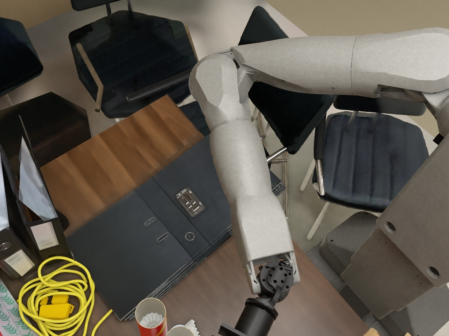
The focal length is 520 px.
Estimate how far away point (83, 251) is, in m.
1.372
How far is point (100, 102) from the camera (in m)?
1.787
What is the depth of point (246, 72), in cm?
106.0
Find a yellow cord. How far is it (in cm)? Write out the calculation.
Pixel: (53, 312)
Opposite edges: (18, 296), (94, 296)
Apparent span = 94 - 18 = 76 px
Actual span ~ 18.5 cm
Distance from the camera = focal length * actual span / apparent span = 520 * 18.5 / 76 = 126.6 cm
